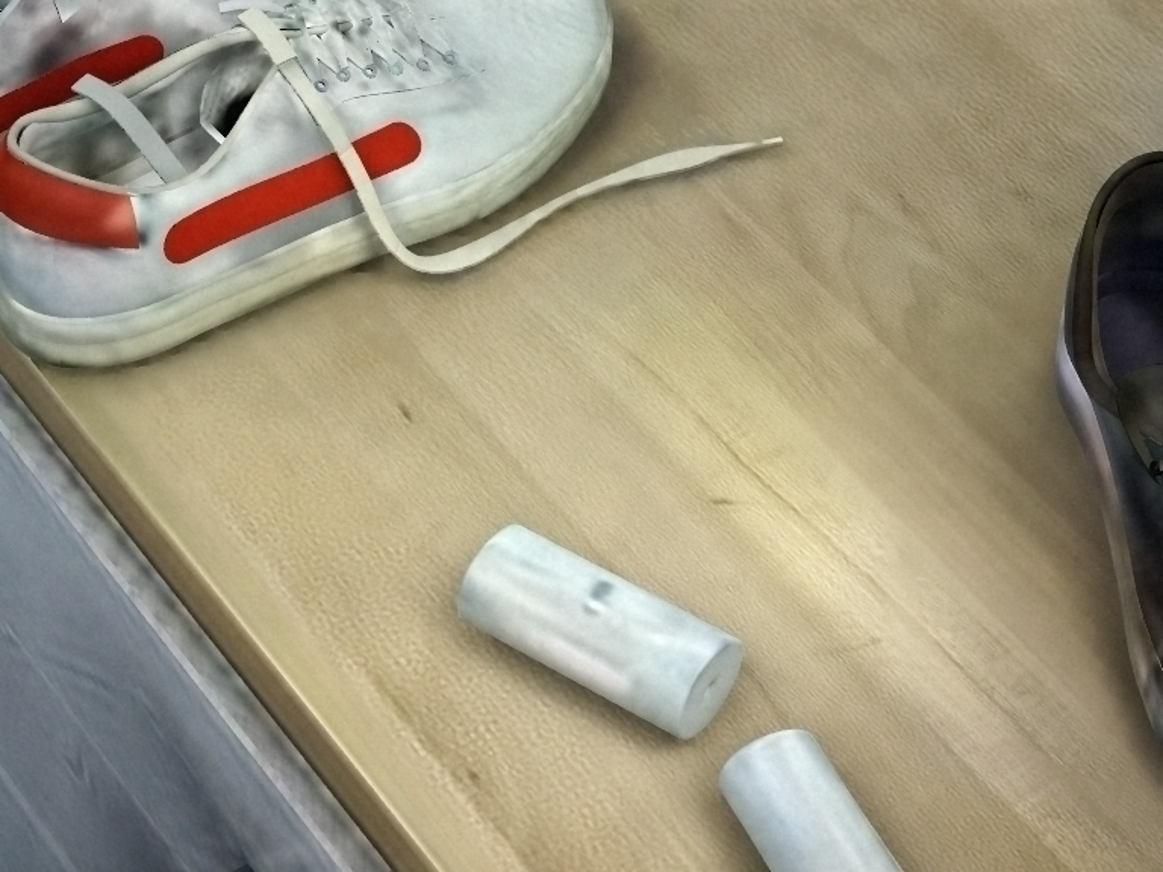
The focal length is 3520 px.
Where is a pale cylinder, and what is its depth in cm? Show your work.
Pixel: (535, 582)
Endpoints: (472, 561), (726, 698)
Size in the image = sqrt((726 - 472)**2 + (698 - 561)**2) = 289 px
Actual size ~ 8.5 cm
Distance from the camera = focal length * actual size / size in the image = 3520 * 8.5 / 289 = 103.5 cm
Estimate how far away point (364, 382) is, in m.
1.14
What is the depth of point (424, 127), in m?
1.16
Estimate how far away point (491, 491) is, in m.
1.11
